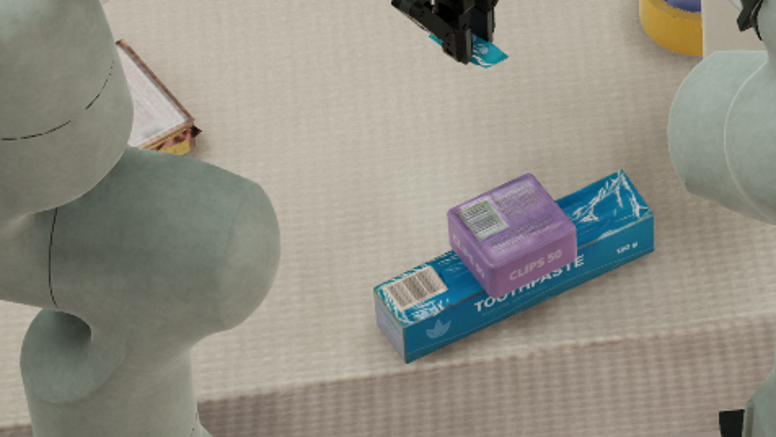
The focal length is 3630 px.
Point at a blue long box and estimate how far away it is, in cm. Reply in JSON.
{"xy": [444, 289], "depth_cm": 262.5}
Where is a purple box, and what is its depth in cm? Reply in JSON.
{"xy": [506, 255], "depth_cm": 259.9}
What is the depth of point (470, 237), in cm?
261.2
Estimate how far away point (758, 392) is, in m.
2.483
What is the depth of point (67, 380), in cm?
232.6
